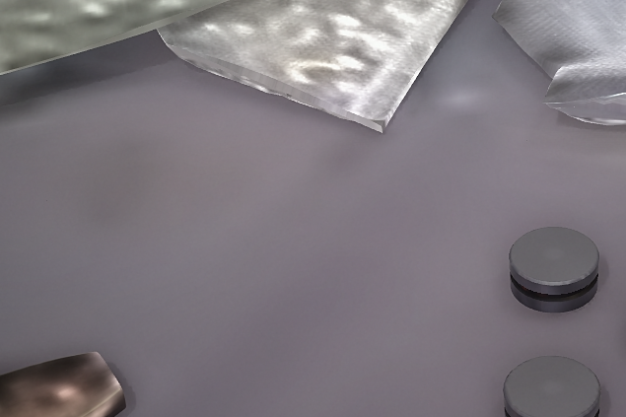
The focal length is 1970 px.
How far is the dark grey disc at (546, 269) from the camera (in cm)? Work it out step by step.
True size ≈ 3.3 cm
Endpoints: (509, 269), (598, 269)
Size in the image = 598 - 509 = 89 px
Distance from the camera = focal length × true size / size in the image = 1970 × 3.3 / 89 = 73.0 cm
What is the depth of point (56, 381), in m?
0.71
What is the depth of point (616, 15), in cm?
86.2
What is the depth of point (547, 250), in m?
0.75
